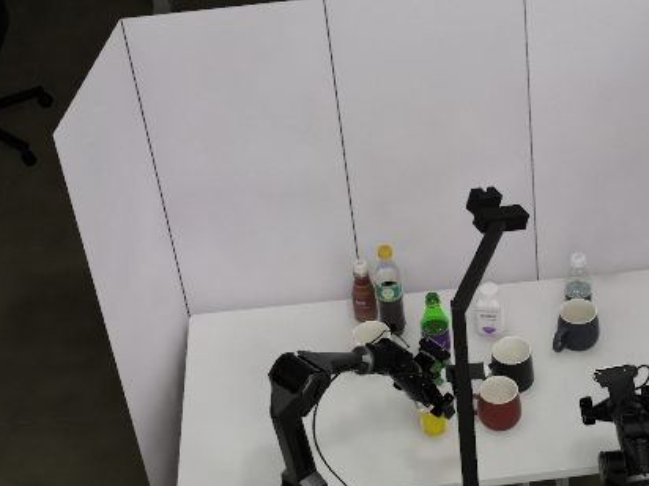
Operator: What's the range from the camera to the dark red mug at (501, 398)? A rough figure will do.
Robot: 11 feet.
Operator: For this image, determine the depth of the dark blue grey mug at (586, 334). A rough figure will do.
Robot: Depth: 11 feet.
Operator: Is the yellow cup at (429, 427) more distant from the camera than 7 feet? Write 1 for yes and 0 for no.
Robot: 1
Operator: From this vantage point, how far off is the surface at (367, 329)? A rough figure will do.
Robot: It's 11 feet away.
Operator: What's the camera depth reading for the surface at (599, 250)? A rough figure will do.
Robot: About 11 feet from the camera.
